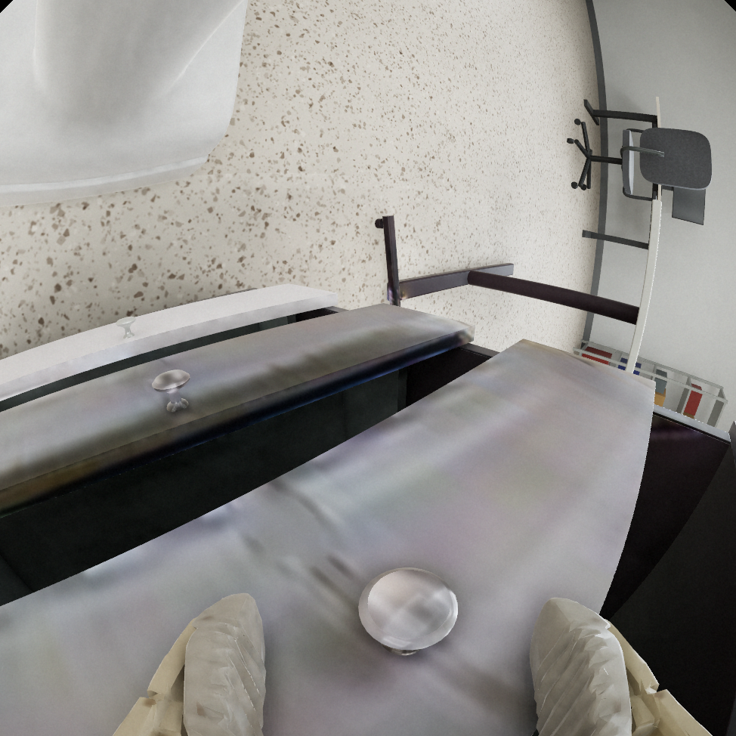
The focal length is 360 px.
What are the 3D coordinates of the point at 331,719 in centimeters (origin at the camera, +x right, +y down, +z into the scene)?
(-1.0, 9.4, 6.2)

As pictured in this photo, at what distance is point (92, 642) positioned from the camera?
0.07 meters

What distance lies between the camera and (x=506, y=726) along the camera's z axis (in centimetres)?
5.5

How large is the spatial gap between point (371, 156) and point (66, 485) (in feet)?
3.29

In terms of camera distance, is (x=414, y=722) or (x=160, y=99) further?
(x=160, y=99)

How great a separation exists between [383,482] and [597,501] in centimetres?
10.2

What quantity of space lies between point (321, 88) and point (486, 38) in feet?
3.54

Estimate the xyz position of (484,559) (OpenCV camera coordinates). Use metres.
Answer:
(0.043, 0.070, 0.113)

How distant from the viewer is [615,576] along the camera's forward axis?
28.5cm

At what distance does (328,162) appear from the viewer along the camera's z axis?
794mm

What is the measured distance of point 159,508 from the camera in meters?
0.33

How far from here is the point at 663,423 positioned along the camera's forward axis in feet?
0.75

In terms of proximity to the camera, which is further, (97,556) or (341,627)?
(97,556)

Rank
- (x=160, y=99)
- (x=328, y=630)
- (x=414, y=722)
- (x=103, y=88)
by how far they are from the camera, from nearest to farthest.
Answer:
(x=414, y=722) < (x=328, y=630) < (x=103, y=88) < (x=160, y=99)

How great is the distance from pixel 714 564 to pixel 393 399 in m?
0.37

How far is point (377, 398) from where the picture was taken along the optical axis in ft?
1.48

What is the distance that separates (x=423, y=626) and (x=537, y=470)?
4.38 inches

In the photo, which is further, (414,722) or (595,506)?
(595,506)

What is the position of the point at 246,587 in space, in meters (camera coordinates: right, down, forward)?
(-0.042, 0.076, 0.102)

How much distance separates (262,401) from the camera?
23.2 centimetres

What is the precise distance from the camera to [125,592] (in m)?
0.09

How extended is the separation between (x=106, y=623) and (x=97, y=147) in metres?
0.45

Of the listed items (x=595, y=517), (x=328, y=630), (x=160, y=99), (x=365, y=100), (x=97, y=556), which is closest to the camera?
(x=328, y=630)
